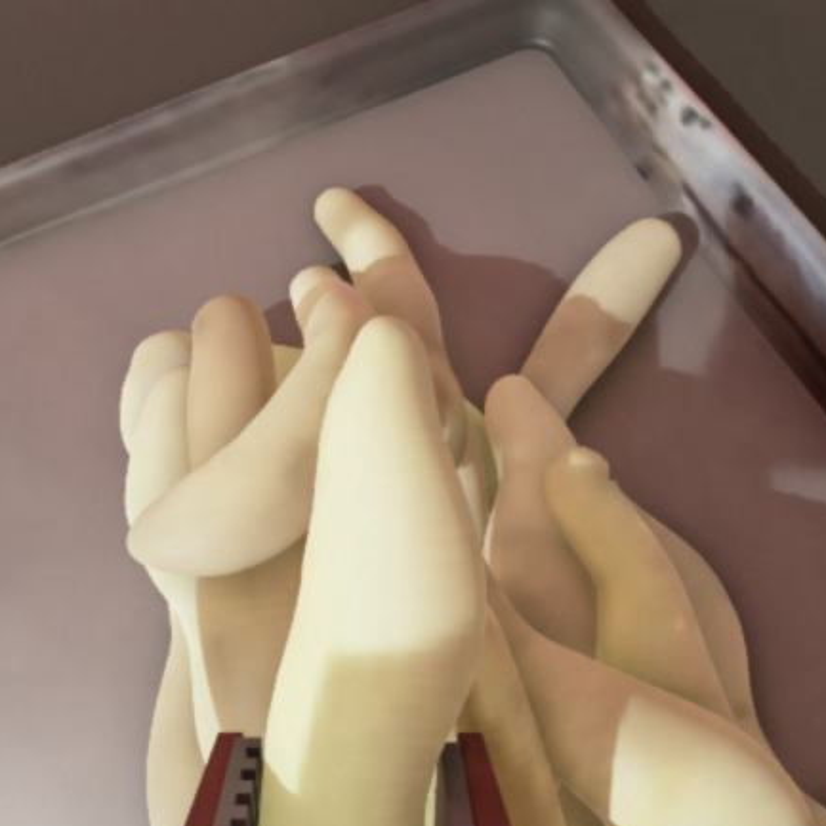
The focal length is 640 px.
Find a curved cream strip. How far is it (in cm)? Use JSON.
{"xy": [365, 760], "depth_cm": 8.2}
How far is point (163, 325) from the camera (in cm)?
26.7
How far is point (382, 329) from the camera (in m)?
0.097
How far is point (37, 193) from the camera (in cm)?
27.8
